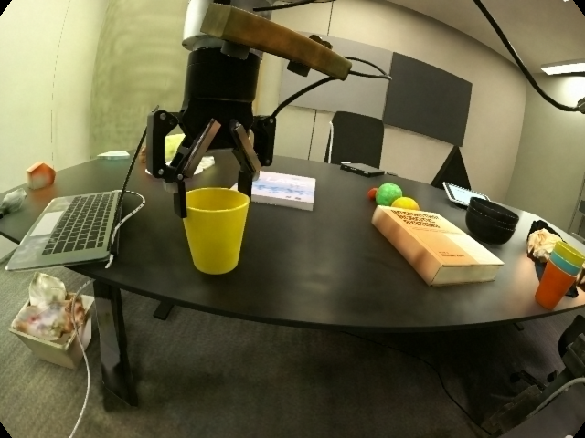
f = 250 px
### The thick book seen at (463, 263): less than 0.8 m from camera? Yes or no?
yes

### The orange cup seen at (551, 292): less than 0.13 m from camera? Yes or no?
no

### The yellow cup seen at (228, 211): less than 0.1 m from camera? Yes or no?
no

### The waste bin seen at (51, 312): less than 0.2 m from camera? Yes or no?
no

